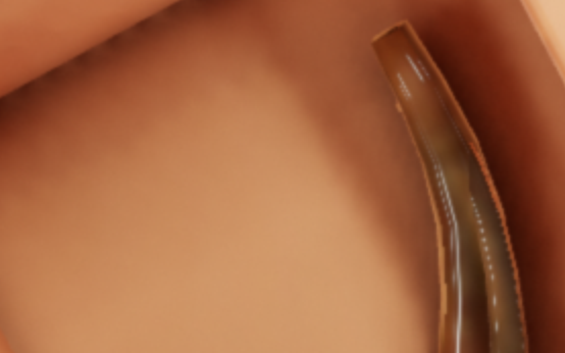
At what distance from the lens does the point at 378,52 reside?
0.508 ft

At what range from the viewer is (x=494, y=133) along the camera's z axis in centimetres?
17.0

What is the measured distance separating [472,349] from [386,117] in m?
0.04

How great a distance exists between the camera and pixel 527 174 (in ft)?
0.56

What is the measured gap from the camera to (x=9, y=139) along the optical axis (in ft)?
0.58

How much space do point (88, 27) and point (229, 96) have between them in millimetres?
26

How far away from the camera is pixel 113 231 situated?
17.6 centimetres

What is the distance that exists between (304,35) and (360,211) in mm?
31

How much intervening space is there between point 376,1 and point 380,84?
14 mm

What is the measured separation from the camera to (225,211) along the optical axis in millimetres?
174

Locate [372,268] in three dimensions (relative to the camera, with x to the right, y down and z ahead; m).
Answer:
(0.015, 0.016, 0.173)

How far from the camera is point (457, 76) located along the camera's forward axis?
6.69 inches

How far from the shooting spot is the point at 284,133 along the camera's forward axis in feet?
0.57

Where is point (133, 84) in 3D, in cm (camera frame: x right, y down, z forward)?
(-2.5, -1.5, 17.4)

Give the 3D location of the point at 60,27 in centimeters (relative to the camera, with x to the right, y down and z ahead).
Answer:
(-3.2, -2.1, 15.0)

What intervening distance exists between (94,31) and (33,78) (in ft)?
0.06

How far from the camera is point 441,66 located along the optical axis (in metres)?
0.17
